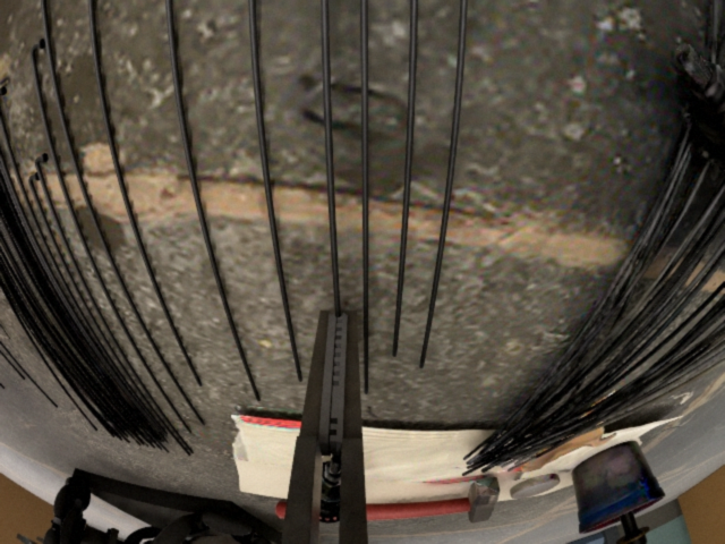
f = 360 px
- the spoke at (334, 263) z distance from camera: 120 mm.
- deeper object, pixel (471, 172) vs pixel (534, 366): Pixel (534, 366).
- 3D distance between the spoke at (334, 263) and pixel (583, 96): 103 mm.
